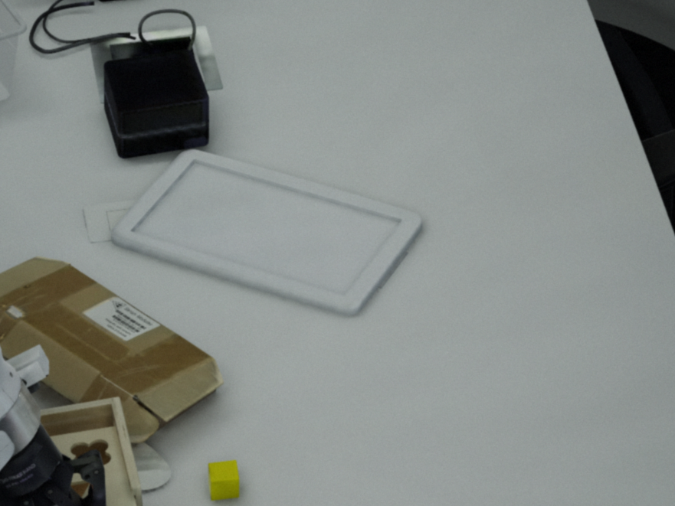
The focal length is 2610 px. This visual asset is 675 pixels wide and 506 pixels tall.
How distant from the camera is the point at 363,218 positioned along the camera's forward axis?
3153 mm

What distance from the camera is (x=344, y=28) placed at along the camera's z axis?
3.483 m

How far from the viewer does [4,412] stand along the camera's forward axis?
2.408 metres

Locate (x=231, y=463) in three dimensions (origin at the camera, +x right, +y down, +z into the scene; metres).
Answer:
(-0.113, 0.226, 2.790)

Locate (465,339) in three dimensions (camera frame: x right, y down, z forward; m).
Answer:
(0.147, 0.099, 2.985)

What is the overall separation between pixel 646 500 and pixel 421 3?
98.7 cm

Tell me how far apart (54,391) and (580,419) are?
1.903ft

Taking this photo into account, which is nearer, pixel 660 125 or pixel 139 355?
pixel 139 355

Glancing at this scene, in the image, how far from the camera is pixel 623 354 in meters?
2.959

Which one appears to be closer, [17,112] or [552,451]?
[552,451]

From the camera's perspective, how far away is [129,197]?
3.205 meters

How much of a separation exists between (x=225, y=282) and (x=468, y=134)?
41.4 centimetres

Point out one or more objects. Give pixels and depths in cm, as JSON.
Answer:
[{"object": "black box", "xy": [178, 102], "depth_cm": 323.7}, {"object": "yellow cube", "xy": [226, 487], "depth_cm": 277.7}, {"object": "white rectangular panel", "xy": [231, 232], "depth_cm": 313.7}]

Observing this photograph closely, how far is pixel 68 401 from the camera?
2.915m

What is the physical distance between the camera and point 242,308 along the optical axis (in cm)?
303.6

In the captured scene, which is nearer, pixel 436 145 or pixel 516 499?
pixel 516 499

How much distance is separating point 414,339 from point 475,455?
8.04 inches

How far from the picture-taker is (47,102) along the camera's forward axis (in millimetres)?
3365
